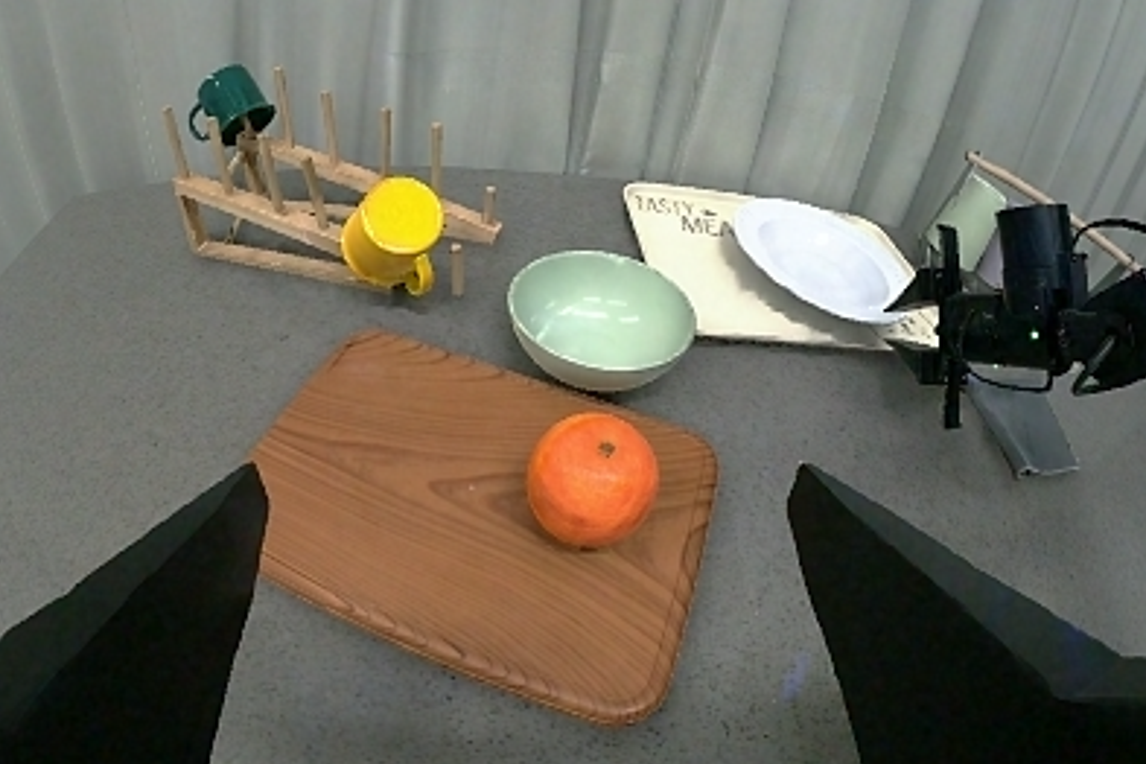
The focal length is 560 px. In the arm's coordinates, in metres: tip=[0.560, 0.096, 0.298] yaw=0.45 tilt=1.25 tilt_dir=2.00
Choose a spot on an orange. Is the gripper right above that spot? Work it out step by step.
Orange: pixel (584, 485)
Spot straight below the gripper: (498, 715)
Gap right in the image ~ 0.041 m
Gap up in the image ~ 0.101 m
Image right, in the arm's axes = (cos(yaw), sin(yaw)) = (cos(0.45), sin(0.45)) = (0.900, 0.435)
Image up, in the arm's axes = (-sin(yaw), cos(yaw)) = (-0.435, 0.900)
Move = gap right * image right + gap up * image up = 0.041 * (0.900, 0.435) + 0.101 * (-0.435, 0.900) = (-0.007, 0.109) m
Target = tip + move = (0.560, 0.096) + (-0.007, 0.109) = (0.553, 0.205) m
Distance to move = sqrt((-0.007)**2 + 0.109**2) = 0.109 m
Lined up (within 0.02 m)? 0.109 >= 0.02, so no
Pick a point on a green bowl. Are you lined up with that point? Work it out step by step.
Green bowl: pixel (567, 298)
Spot straight below the gripper: (498, 715)
Gap right in the image ~ 0.055 m
Gap up in the image ~ 0.326 m
Image right, in the arm's axes = (cos(yaw), sin(yaw)) = (cos(0.45), sin(0.45)) = (0.900, 0.435)
Image up, in the arm's axes = (-sin(yaw), cos(yaw)) = (-0.435, 0.900)
Move = gap right * image right + gap up * image up = 0.055 * (0.900, 0.435) + 0.326 * (-0.435, 0.900) = (-0.092, 0.317) m
Target = tip + move = (0.560, 0.096) + (-0.092, 0.317) = (0.468, 0.413) m
Distance to move = sqrt((-0.092)**2 + 0.317**2) = 0.330 m
Lined up (within 0.02 m)? 0.330 >= 0.02, so no
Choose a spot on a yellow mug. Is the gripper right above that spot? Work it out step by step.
Yellow mug: pixel (406, 208)
Spot straight below the gripper: (498, 715)
Gap right in the image ~ -0.077 m
Gap up in the image ~ 0.331 m
Image right, in the arm's axes = (cos(yaw), sin(yaw)) = (cos(0.45), sin(0.45)) = (0.900, 0.435)
Image up, in the arm's axes = (-sin(yaw), cos(yaw)) = (-0.435, 0.900)
Move = gap right * image right + gap up * image up = -0.077 * (0.900, 0.435) + 0.331 * (-0.435, 0.900) = (-0.213, 0.264) m
Target = tip + move = (0.560, 0.096) + (-0.213, 0.264) = (0.347, 0.360) m
Distance to move = sqrt((-0.213)**2 + 0.264**2) = 0.339 m
Lined up (within 0.02 m)? 0.339 >= 0.02, so no
